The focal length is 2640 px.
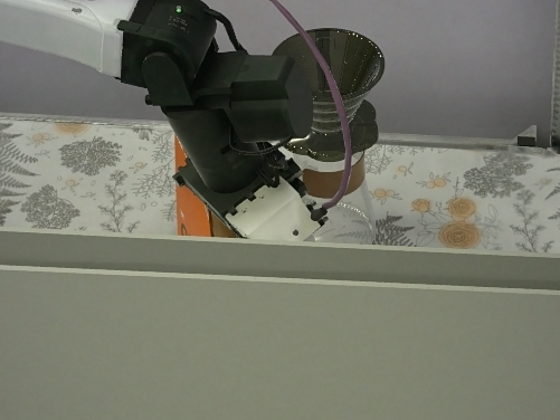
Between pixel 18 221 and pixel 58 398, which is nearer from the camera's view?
pixel 58 398

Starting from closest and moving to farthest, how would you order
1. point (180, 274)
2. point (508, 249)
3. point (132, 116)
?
point (180, 274)
point (508, 249)
point (132, 116)

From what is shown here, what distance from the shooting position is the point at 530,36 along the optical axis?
8.640 feet

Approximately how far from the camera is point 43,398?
1.225 m

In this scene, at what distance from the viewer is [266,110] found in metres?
2.191

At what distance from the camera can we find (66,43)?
219.7 centimetres

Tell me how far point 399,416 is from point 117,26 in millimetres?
1006

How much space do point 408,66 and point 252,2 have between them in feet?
0.568

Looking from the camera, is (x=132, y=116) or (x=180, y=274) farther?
(x=132, y=116)

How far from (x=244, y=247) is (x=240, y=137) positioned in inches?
40.57

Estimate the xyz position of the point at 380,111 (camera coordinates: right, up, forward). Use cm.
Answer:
(10.4, 10.2, 272.5)

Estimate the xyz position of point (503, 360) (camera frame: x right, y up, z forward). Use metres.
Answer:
(0.100, -0.067, 1.180)

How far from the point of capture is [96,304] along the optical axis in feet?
3.876

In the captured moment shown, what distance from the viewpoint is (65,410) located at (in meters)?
1.229

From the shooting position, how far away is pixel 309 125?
2224 millimetres

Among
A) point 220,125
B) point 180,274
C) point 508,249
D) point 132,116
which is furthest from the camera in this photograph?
point 132,116

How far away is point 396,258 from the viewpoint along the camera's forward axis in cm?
118.7

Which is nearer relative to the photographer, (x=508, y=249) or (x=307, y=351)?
(x=307, y=351)

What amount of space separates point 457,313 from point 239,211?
1.116m

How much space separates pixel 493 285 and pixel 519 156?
145.7cm

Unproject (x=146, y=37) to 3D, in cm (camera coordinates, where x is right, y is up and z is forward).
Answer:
(-10.9, 14.2, 216.2)

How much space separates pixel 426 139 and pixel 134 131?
301 mm

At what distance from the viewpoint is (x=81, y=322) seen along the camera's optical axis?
1190 millimetres
